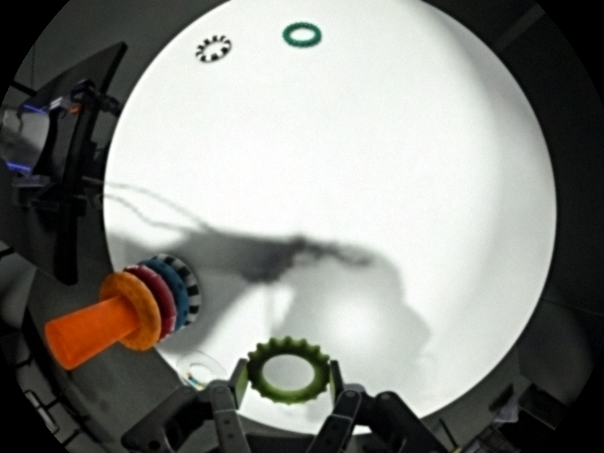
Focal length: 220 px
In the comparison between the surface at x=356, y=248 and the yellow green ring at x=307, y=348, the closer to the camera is the yellow green ring at x=307, y=348.
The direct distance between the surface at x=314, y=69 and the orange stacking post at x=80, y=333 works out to 15.6in.
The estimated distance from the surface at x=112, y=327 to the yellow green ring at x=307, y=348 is 6.7in.
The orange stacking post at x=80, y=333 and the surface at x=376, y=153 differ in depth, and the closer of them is the orange stacking post at x=80, y=333.
